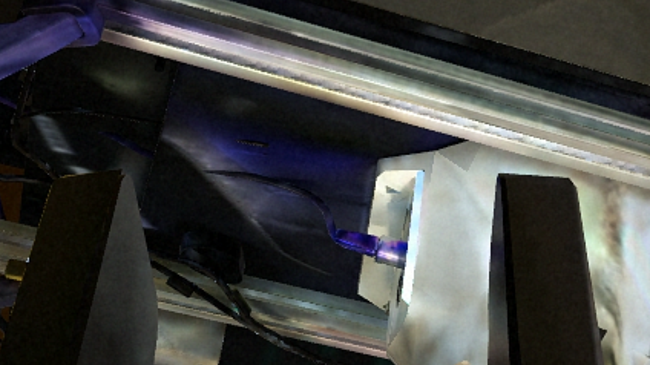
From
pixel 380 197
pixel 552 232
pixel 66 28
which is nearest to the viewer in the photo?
pixel 552 232

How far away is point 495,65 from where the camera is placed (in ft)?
2.067

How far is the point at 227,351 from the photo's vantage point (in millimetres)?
964

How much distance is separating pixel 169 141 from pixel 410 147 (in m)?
0.136

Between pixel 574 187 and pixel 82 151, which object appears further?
pixel 82 151

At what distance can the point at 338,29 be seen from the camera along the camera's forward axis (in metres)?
0.616

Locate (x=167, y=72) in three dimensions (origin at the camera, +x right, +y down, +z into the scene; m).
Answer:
(-0.086, -0.060, 0.684)

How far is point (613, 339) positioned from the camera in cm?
60.6

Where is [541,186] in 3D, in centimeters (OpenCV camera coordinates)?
(1.9, 0.0, 10.6)

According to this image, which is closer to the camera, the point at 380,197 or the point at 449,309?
the point at 449,309

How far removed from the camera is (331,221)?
0.699 meters

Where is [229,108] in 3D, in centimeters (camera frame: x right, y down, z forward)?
(-5.1, -4.0, 66.8)

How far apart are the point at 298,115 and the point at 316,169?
50 millimetres

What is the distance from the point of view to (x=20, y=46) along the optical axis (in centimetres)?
56.3

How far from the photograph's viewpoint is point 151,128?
730mm

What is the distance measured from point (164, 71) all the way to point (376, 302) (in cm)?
22.0

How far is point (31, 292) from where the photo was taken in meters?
0.100

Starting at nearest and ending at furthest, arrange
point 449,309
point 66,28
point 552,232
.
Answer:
1. point 552,232
2. point 66,28
3. point 449,309

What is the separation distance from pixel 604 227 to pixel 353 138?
0.144 metres

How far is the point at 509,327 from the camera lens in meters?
0.095
